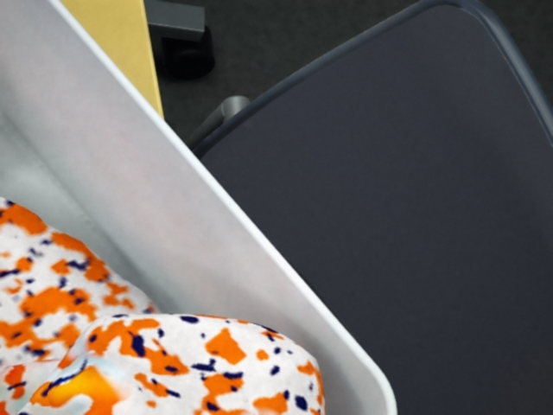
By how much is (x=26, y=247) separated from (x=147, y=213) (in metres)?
0.07

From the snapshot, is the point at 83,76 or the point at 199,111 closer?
the point at 83,76

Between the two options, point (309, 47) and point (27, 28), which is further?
point (309, 47)

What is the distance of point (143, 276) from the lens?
114.9 centimetres

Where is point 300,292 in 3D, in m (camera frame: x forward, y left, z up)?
(0.983, -0.011, -0.040)

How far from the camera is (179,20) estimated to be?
2.34 m

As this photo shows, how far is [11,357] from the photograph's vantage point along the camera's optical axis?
1.06m

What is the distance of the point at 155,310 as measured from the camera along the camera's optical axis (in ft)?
3.62

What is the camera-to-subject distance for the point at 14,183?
3.869 feet

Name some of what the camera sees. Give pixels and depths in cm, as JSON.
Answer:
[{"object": "chair", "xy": [186, 25], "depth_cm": 234.1}]

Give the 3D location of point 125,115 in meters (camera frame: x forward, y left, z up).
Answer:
(1.045, 0.076, 0.046)

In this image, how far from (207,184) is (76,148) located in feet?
0.47

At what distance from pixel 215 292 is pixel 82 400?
15.4 centimetres

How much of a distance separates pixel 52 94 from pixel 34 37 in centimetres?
3.8

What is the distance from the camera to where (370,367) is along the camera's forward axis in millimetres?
966

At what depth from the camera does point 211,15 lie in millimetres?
2474

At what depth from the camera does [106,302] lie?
43.14 inches
